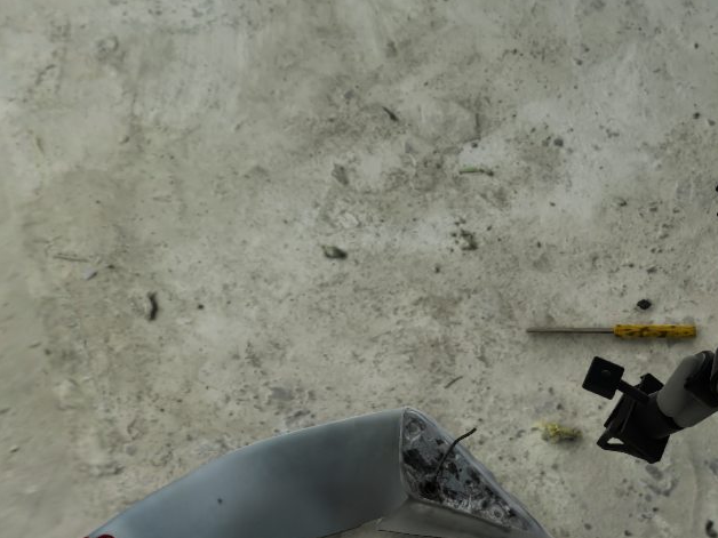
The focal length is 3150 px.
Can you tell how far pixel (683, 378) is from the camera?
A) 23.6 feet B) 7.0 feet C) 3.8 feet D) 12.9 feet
D)
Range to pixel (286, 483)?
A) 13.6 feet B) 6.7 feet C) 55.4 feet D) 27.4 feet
A)
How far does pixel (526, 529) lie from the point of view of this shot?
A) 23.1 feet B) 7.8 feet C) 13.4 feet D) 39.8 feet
C)
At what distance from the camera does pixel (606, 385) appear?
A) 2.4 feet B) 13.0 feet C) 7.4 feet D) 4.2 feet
B)
